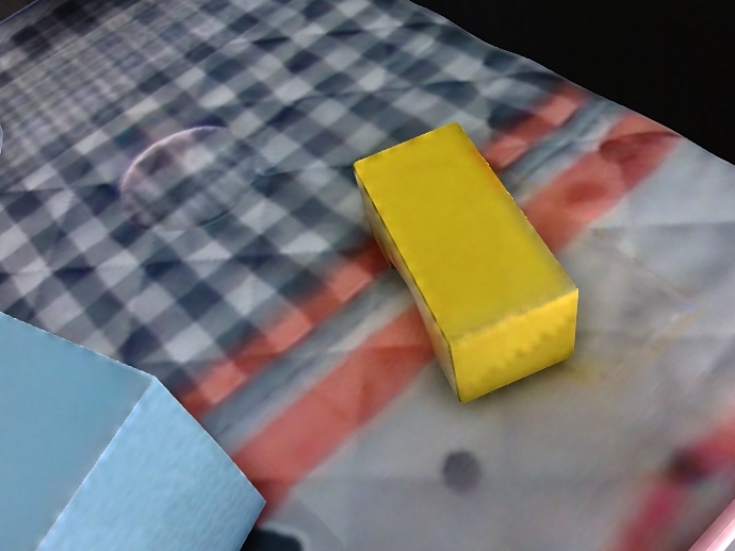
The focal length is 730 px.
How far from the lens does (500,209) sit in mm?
163

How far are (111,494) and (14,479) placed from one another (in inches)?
0.55

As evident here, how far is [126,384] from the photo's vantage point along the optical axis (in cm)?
11.4

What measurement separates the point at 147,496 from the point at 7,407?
26 mm

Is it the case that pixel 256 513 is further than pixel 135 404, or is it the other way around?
pixel 256 513

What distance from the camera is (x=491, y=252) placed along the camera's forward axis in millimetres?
156

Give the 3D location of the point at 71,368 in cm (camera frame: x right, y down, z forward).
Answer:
(-4.8, 1.5, 11.8)

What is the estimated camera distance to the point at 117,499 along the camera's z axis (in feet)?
0.373

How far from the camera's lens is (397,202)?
170 mm

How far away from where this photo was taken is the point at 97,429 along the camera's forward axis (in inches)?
4.34

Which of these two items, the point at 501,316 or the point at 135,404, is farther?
the point at 501,316

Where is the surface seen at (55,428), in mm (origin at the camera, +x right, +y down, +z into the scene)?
(-48, 24, 112)

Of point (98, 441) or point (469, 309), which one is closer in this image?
point (98, 441)

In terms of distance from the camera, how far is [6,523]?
104 millimetres

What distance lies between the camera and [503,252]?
155 mm

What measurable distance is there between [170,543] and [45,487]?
0.032 m
